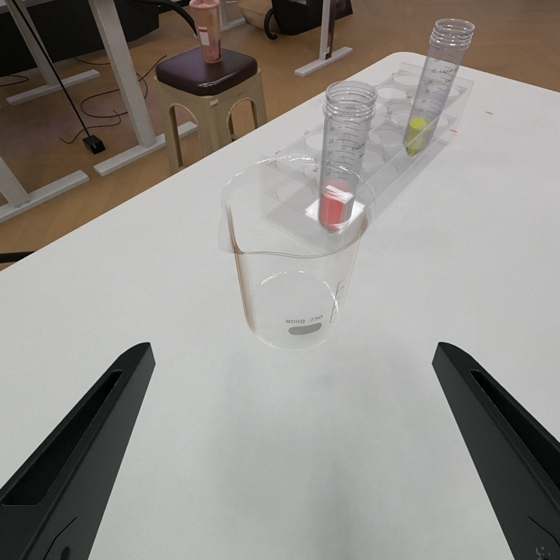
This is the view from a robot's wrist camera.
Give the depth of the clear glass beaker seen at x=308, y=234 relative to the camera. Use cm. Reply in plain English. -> The depth is 23.5cm.
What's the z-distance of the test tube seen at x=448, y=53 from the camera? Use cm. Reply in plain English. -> 27.2cm from the camera.
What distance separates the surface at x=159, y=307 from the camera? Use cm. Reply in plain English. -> I'd say 25.3cm.
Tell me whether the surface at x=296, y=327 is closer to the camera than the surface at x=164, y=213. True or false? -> True
